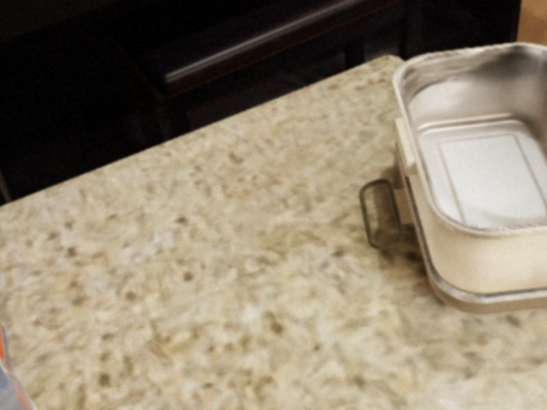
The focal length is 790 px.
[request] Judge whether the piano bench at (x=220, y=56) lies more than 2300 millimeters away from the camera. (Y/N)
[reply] N
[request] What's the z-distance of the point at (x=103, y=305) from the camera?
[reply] ~536 millimeters
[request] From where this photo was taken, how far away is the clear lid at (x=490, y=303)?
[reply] ~482 millimeters
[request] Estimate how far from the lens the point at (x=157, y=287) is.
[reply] ~542 millimeters
